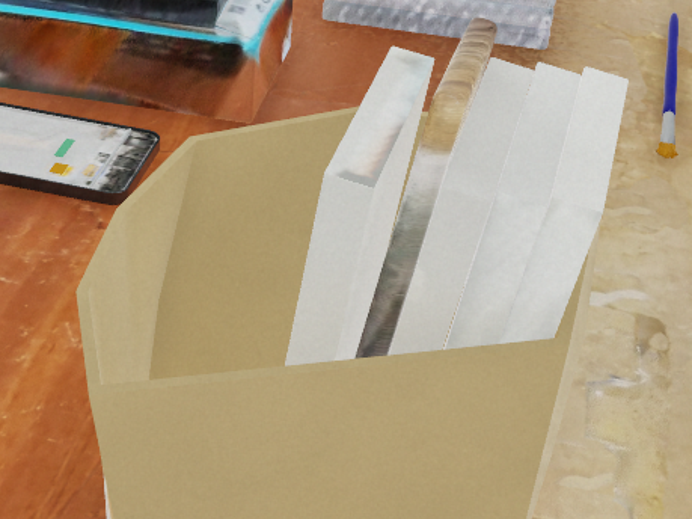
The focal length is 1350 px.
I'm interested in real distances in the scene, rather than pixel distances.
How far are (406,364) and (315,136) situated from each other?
14.3 centimetres

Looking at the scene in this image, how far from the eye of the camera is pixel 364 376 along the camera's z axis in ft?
1.24

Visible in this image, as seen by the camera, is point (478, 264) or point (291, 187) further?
point (291, 187)

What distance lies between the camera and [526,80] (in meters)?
0.44

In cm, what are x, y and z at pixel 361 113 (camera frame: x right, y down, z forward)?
(0.5, -4.4, 41.0)

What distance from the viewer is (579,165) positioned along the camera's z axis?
0.40 metres

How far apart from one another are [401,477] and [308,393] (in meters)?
0.05

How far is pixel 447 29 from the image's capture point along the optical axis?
868mm

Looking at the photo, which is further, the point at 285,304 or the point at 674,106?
the point at 674,106

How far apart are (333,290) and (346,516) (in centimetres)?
7.0

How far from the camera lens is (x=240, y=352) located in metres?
0.54

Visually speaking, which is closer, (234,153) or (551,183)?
(551,183)

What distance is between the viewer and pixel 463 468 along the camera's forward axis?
1.358 feet

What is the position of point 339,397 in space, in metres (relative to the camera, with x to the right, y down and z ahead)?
(-0.002, 0.039, 0.380)

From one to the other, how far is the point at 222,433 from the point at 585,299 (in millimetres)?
177

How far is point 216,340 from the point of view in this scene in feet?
1.76

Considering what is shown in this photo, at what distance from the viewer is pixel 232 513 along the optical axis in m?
0.40

